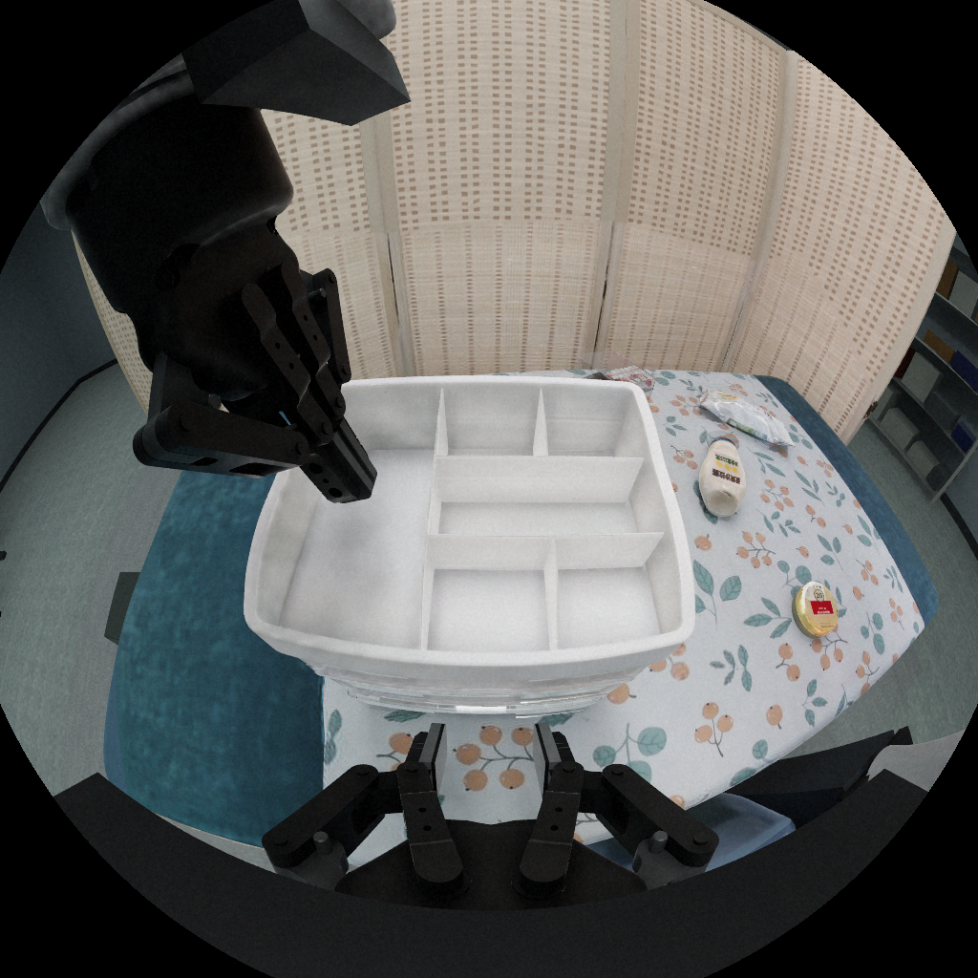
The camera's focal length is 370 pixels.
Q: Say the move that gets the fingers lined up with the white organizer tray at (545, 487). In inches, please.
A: right 1.3 inches, up 5.1 inches
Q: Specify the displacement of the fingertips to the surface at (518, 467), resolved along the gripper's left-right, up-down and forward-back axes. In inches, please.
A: right 0.6 inches, up 5.5 inches, forward 1.4 inches
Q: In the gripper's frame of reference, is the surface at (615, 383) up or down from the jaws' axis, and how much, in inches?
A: up 7.7 inches
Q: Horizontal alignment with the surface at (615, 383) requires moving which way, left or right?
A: right
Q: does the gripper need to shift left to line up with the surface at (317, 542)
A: yes
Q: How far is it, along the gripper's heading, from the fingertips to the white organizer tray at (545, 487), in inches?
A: about 1.9 inches
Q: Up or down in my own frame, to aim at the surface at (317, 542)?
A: up
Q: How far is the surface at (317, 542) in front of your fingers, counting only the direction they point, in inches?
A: about 1.7 inches
